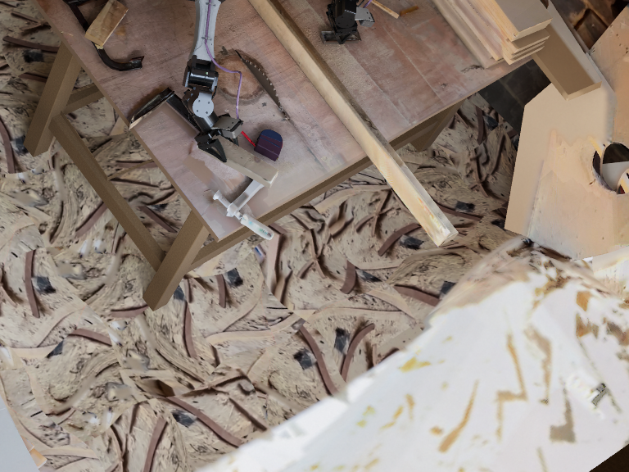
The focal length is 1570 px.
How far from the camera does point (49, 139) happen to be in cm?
502.3

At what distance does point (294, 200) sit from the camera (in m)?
5.062

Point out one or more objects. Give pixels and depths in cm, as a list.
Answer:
- wooden board (468, 38): 492.6 cm
- long wooden strip (341, 95): 454.8 cm
- wooden block (112, 11): 446.0 cm

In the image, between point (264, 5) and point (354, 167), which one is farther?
point (354, 167)

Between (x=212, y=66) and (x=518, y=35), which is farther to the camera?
(x=518, y=35)

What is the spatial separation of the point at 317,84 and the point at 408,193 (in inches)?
16.95

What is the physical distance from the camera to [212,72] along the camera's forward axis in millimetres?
4201

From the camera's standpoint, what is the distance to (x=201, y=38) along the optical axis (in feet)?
13.777

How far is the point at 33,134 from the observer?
16.386 feet

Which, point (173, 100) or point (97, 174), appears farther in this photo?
point (97, 174)

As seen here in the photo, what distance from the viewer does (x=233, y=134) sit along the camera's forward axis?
418.6cm

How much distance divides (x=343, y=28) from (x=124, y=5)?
64.4 centimetres

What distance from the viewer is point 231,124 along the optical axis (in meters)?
4.202

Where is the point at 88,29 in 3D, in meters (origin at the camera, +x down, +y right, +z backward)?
(-0.574, -0.631, -4.381)

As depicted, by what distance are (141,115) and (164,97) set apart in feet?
0.345

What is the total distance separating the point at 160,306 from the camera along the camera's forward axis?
490.4 cm

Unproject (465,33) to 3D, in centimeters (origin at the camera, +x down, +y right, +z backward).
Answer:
(-63.6, 47.4, -493.3)

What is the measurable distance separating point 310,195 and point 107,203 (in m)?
0.674
